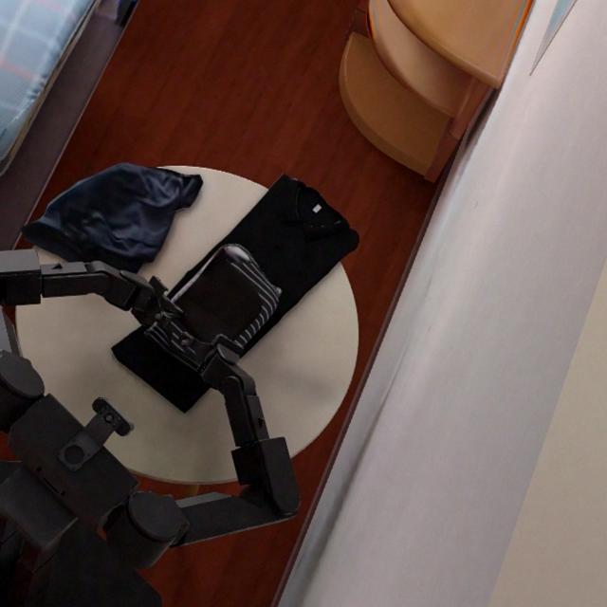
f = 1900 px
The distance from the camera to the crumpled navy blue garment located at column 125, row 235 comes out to 450 cm.
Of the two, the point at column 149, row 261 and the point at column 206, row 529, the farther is the point at column 149, row 261.
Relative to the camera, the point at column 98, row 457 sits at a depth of 381 cm.
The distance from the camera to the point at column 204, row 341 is 436 cm.
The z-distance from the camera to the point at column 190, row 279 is 451 cm.
